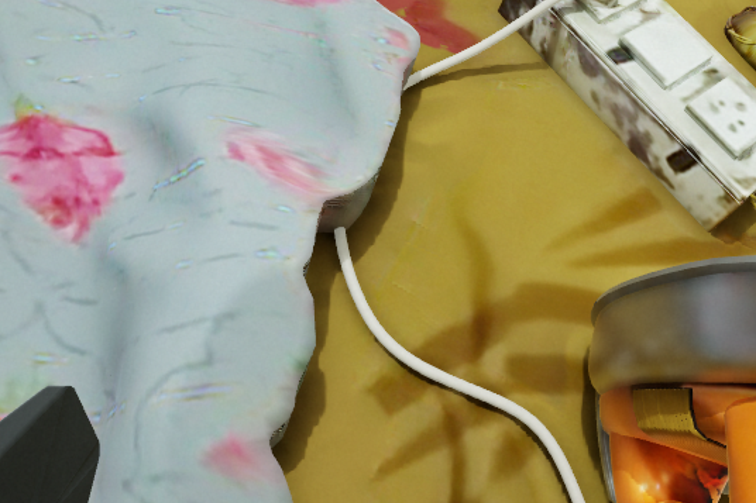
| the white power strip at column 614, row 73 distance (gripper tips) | 432 mm. |
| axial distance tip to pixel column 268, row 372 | 156 mm. |
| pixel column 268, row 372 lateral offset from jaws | 89 mm to the left. |
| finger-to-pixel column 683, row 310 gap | 211 mm. |
